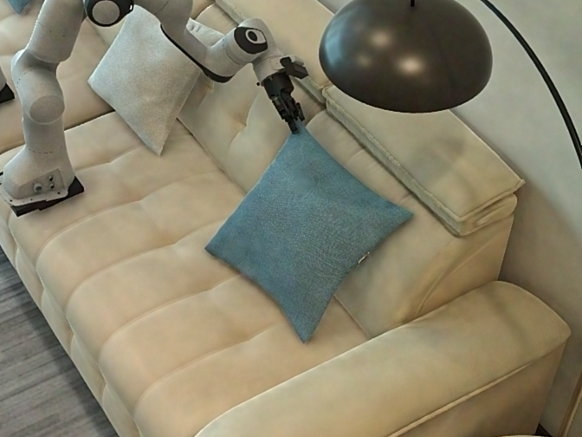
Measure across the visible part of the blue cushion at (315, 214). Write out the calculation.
Physical size ≈ 37.7 cm
Edge pixels: (257, 283), (350, 173)
Size in pixels = √((350 - 257)² + (283 - 173)²) = 144 px
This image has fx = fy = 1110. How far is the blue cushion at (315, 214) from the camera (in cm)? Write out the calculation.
Depth = focal length × physical size / size in pixels = 1110 × 37.7 / 144 = 290.6 cm
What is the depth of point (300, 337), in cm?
282.5
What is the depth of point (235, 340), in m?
2.830
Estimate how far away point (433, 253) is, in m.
2.716
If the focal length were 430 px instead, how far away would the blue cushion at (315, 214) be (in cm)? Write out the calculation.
Depth = focal length × physical size / size in pixels = 430 × 37.7 / 144 = 112.6 cm
